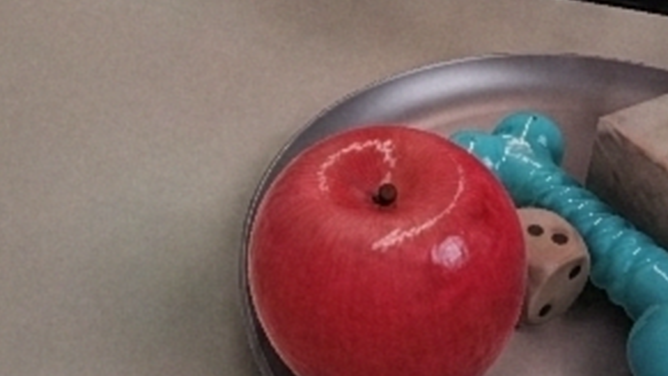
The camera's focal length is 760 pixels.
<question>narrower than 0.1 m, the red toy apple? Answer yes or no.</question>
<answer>yes</answer>
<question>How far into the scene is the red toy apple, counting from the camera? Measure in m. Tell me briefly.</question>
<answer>About 0.197 m from the camera.</answer>
